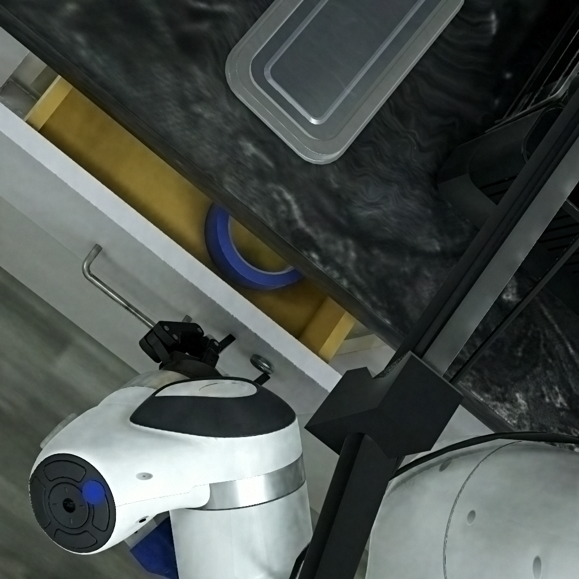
- I'd like the distance from the camera to the blue tape roll @ (x=236, y=269). Report lengths in m.
= 1.34
- Pixel (x=210, y=432) — depth in m?
= 0.98
- I'd like the distance from the camera to pixel (x=91, y=280). Report lengths in m.
= 1.30
